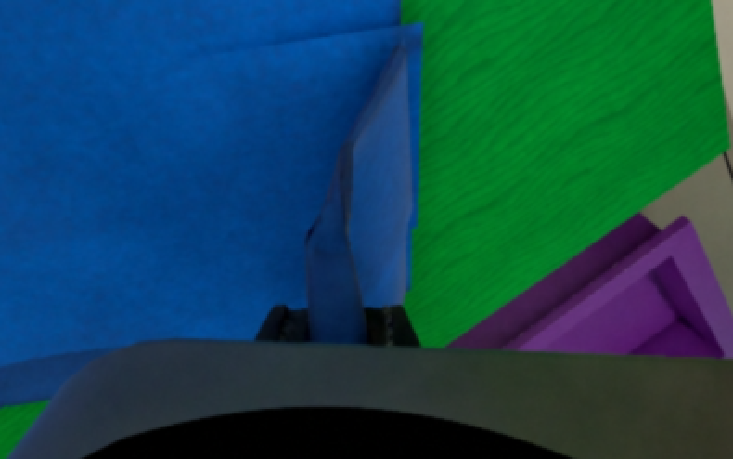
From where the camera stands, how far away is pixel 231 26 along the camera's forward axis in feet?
0.42

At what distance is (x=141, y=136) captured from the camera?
0.14 metres

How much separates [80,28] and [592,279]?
0.38 meters

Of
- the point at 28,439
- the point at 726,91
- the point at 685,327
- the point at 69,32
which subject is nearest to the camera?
the point at 28,439

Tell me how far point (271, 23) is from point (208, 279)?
3.76 inches

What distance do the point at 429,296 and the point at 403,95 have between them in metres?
0.13

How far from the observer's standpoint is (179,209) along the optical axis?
161 millimetres

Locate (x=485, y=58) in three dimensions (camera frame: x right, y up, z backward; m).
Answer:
(0.040, 0.058, -0.170)

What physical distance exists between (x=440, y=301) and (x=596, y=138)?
0.10 metres

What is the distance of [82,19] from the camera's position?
0.386 ft

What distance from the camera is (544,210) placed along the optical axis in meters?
0.23

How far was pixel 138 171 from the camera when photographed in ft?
0.49

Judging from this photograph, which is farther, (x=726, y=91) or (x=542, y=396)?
(x=726, y=91)

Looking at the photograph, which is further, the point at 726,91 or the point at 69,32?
the point at 726,91

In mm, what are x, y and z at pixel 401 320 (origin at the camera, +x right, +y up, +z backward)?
(7, -20, -116)

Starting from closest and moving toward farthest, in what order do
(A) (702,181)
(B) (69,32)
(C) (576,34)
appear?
(B) (69,32) < (C) (576,34) < (A) (702,181)

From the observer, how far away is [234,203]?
0.17 m

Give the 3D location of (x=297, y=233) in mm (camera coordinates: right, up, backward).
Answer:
(-25, -1, -180)

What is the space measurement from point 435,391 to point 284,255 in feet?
0.57

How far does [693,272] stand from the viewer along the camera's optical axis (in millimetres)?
407

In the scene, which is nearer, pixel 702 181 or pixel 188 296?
pixel 188 296

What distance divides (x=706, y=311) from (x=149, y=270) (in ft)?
1.53

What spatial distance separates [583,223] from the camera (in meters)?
0.25
